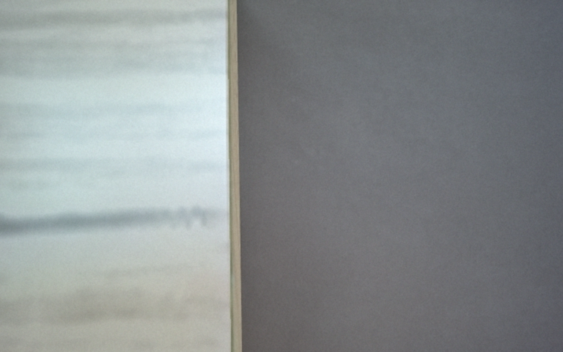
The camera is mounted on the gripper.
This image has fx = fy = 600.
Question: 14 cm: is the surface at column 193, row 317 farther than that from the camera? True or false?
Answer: false

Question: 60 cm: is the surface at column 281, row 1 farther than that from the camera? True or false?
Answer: false

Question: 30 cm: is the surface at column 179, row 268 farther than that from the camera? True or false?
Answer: false

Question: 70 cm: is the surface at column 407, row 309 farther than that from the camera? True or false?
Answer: false

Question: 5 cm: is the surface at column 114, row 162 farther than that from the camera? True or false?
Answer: true

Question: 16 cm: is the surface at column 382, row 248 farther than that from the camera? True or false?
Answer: true

